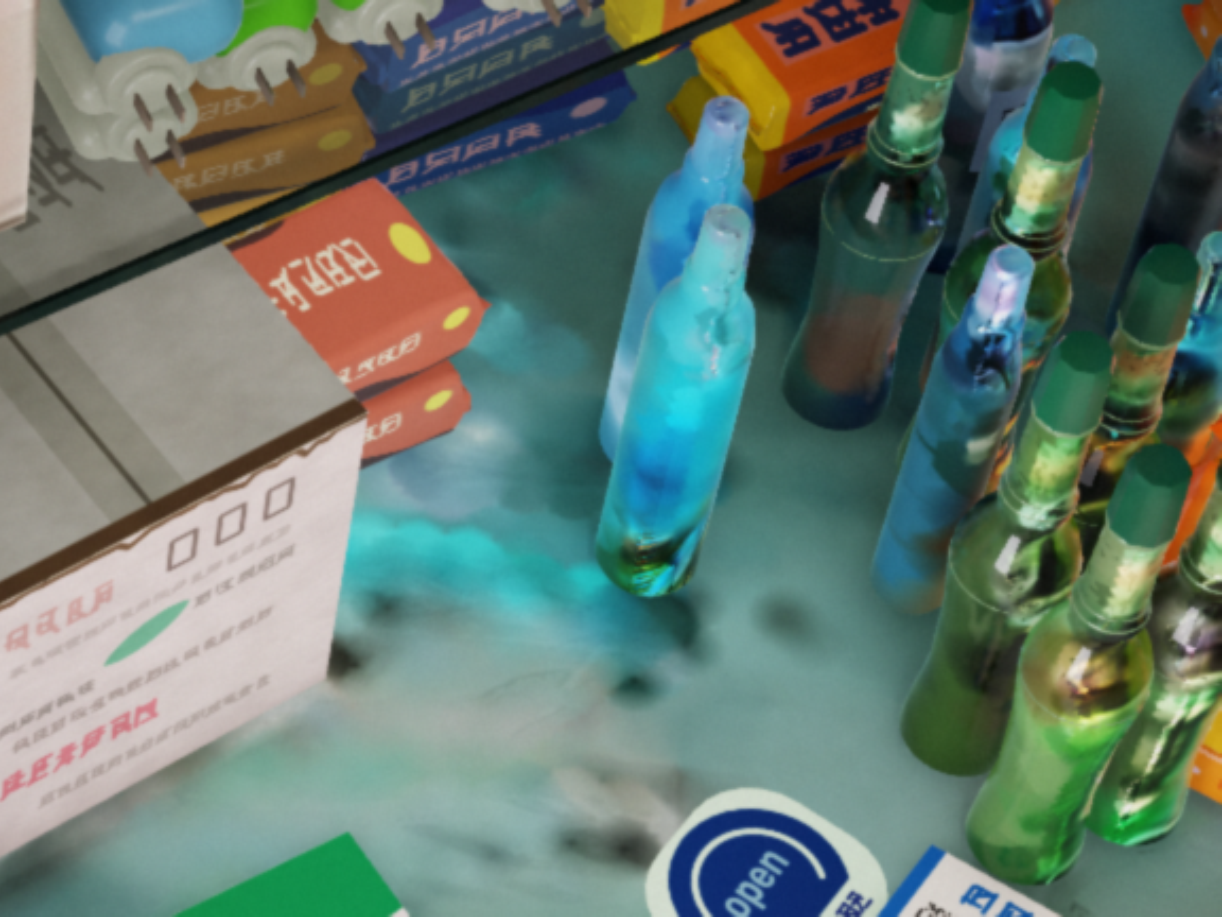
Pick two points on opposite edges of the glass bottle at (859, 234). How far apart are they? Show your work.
Physical span ~ 4.5 cm
Opposite edges: (821, 222), (931, 258)
Span in the image = sqrt((931 - 821)**2 + (258 - 222)**2) = 116 px
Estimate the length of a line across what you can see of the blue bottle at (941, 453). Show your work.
Physical span ~ 3.4 cm
Opposite edges: (908, 443), (992, 469)
Span in the image = sqrt((992 - 908)**2 + (469 - 443)**2) = 88 px
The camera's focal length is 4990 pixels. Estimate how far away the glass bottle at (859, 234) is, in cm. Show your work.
Depth = focal length * physical span / span in the image = 4990 * 4.5 / 116 = 193.6 cm
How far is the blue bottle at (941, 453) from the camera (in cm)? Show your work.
Depth = focal length * physical span / span in the image = 4990 * 3.4 / 88 = 192.8 cm
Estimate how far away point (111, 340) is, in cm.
181.3
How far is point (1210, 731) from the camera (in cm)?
191.9
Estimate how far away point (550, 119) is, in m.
2.099
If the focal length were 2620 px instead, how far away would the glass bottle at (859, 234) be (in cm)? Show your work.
Depth = focal length * physical span / span in the image = 2620 * 4.5 / 116 = 101.6 cm
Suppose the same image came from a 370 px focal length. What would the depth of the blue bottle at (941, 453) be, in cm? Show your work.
Depth = focal length * physical span / span in the image = 370 * 3.4 / 88 = 14.3 cm
